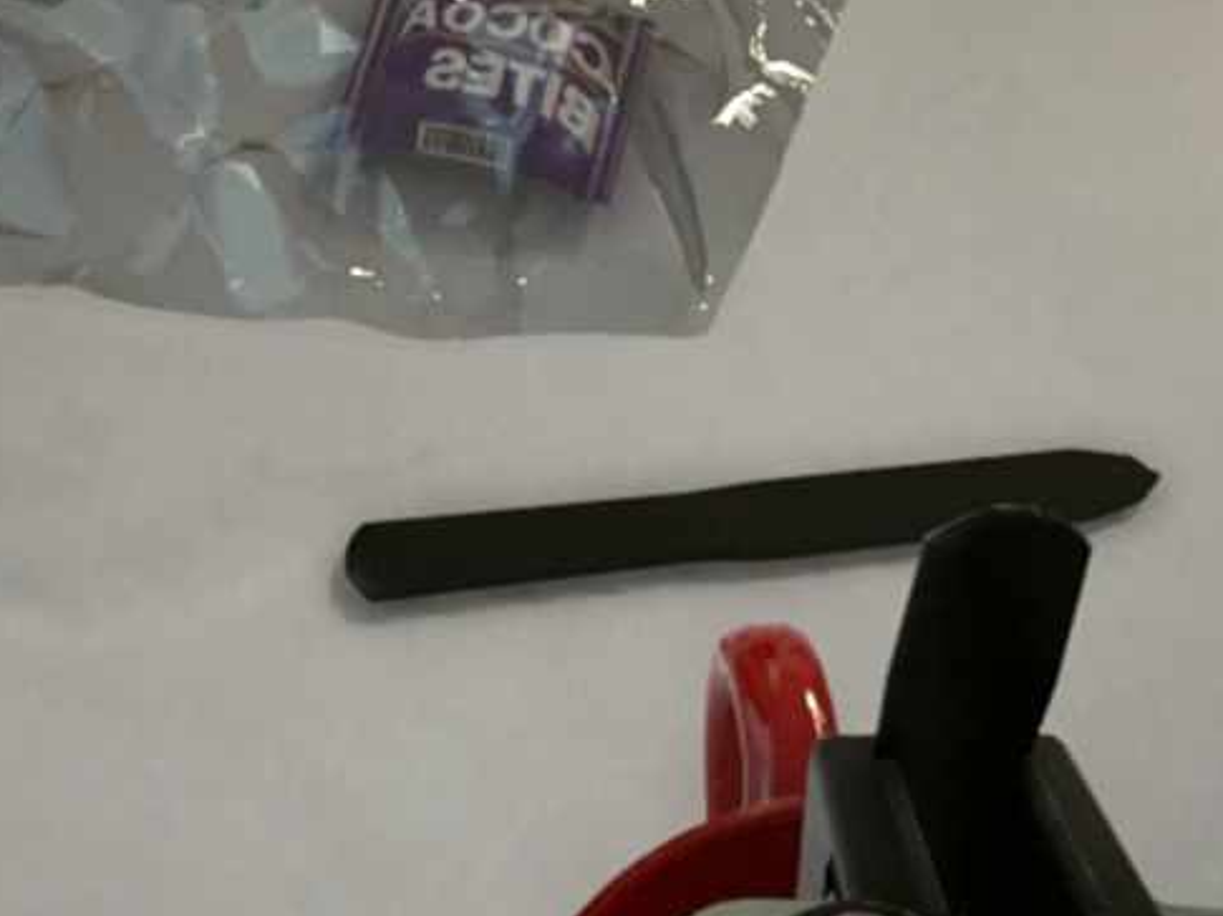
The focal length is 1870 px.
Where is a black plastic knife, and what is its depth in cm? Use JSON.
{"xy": [815, 500], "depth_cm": 35.6}
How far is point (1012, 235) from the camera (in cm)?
38.2
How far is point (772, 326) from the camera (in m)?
0.373
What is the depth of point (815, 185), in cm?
38.5
